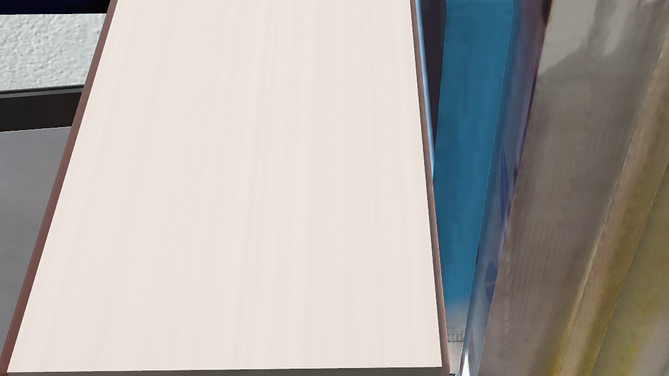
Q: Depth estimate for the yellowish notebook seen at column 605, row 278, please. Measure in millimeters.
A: approx. 224 mm
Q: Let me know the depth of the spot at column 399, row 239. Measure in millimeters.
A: approx. 47 mm
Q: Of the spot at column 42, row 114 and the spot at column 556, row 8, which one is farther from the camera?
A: the spot at column 42, row 114
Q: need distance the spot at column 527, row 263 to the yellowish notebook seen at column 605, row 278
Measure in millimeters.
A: approx. 22 mm
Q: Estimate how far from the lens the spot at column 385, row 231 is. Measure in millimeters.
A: approx. 47 mm
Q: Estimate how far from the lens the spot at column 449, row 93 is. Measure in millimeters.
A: approx. 208 mm
